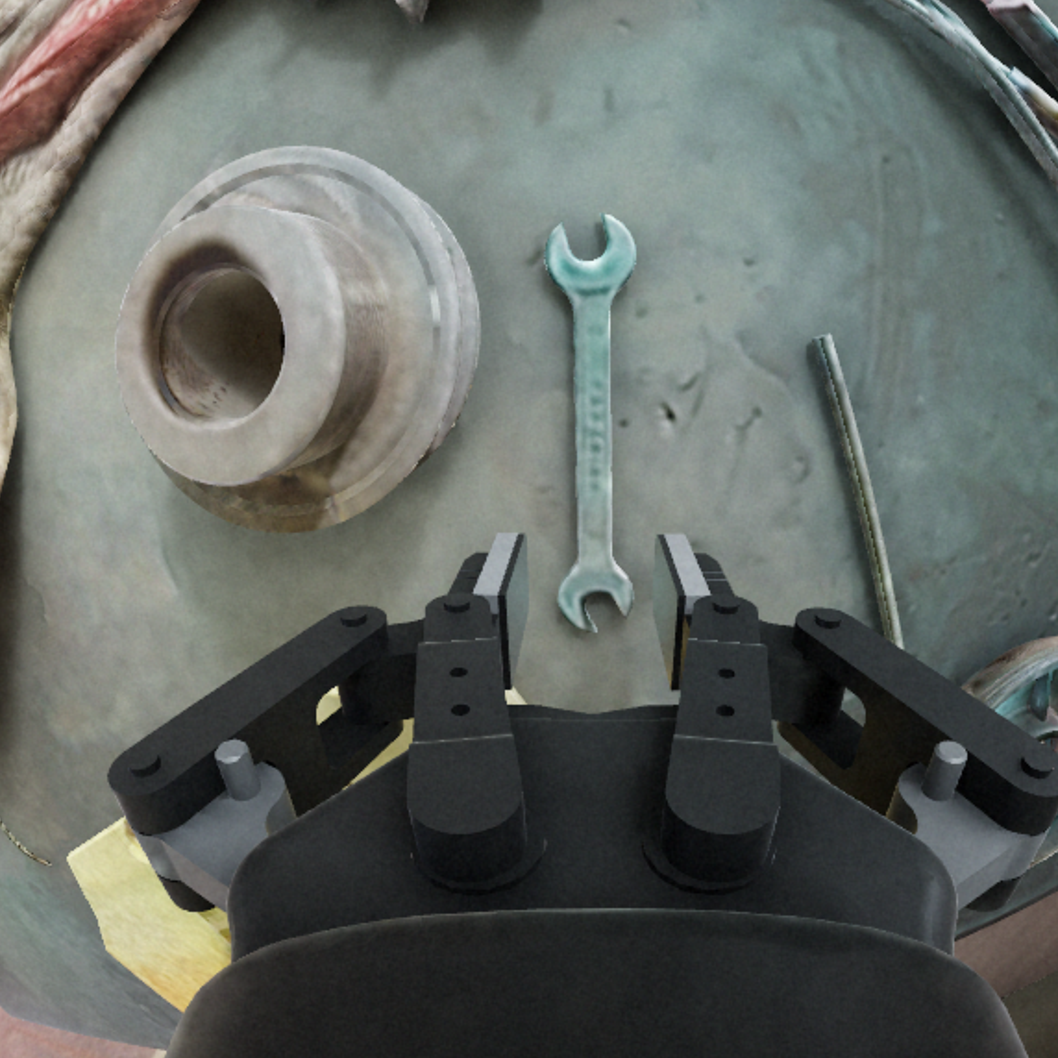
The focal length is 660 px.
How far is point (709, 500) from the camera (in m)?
0.188
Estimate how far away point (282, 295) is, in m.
0.102
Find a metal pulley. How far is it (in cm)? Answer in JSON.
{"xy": [341, 311], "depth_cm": 10.4}
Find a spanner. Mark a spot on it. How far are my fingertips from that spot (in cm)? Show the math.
Where the fingertips would meet: at (590, 580), depth ≈ 15.7 cm
Spanner: at (594, 439), depth ≈ 17.7 cm
Ahead = object depth - fingertip depth = 17.7 - 15.7 = 2.0 cm
Right of the fingertips ≈ 0.1 cm
Down from the fingertips ≈ -3.7 cm
Total distance = √(ahead² + right² + down²) = √(2.0² + 0.1² + (-3.7)²) = 4.2 cm
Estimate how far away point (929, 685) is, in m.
0.093
